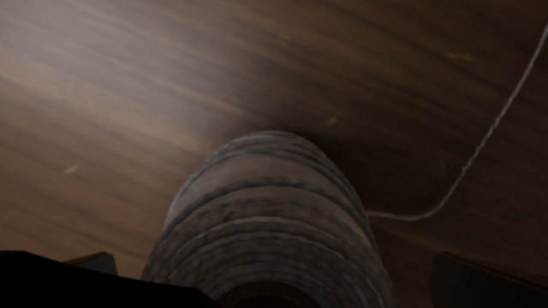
Prompt: Along the approach direction, how far must the gripper still advance to reach the white string at column 542, row 43, in mm?
Response: 81 mm

Prompt: Along the approach direction, how far must the gripper still advance to reach point column 406, row 84, in mm?
Response: 76 mm

Prompt: Along the approach direction, how far must the gripper still advance to reach point column 310, row 92, in mm?
Response: 75 mm

Prompt: Along the approach direction, how far must the gripper still advance to reach point column 76, row 2, in mm?
Response: 88 mm

Prompt: For the next grasp on the white string at column 542, row 43, shift left or shift right?
Response: right

